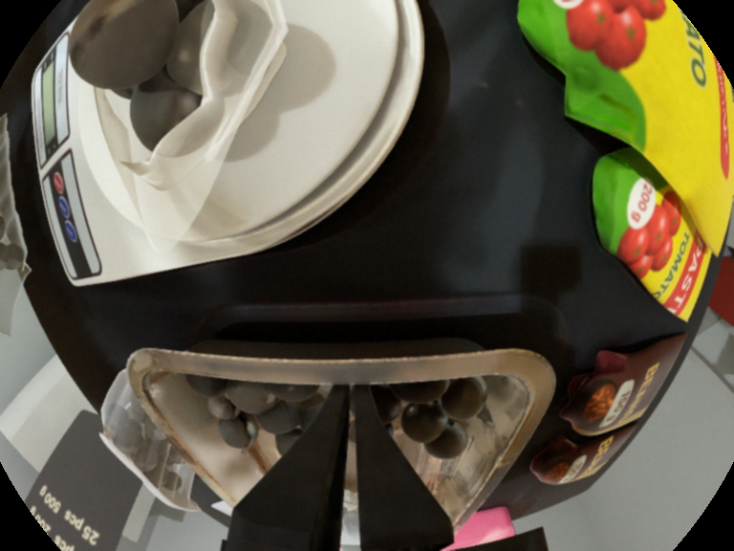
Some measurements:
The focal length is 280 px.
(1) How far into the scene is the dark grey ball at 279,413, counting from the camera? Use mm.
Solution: Approximately 136 mm
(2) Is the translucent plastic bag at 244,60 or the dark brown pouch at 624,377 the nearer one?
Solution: The translucent plastic bag
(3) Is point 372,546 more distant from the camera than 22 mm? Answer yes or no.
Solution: Yes
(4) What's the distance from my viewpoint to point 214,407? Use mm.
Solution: Approximately 139 mm
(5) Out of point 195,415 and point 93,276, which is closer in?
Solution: Point 93,276
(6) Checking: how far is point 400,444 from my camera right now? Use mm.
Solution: Approximately 186 mm
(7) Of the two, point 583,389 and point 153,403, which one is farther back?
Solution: Point 583,389
